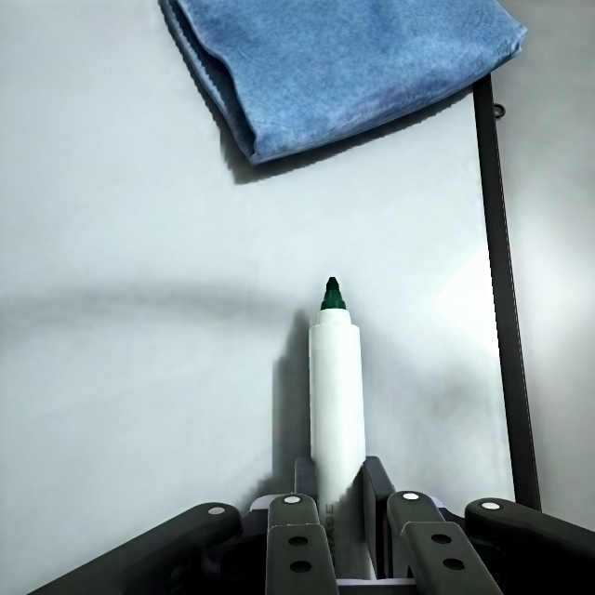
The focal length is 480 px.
the spot at pixel (x=370, y=65) distance from lens:
20.8 centimeters
the spot at pixel (x=206, y=75) camera depth:
22.6 centimeters
the spot at pixel (x=305, y=284) distance from lens:
20.6 centimeters
Distance (the spot at pixel (x=305, y=284), the spot at pixel (x=316, y=157)):
6.2 centimeters
sensor-to-spot at pixel (x=85, y=192) distance:
21.6 centimeters
true distance the spot at pixel (x=85, y=192) to the spot at pixel (x=206, y=75):
7.9 centimeters
range to the spot at pixel (x=532, y=150):
24.1 centimeters
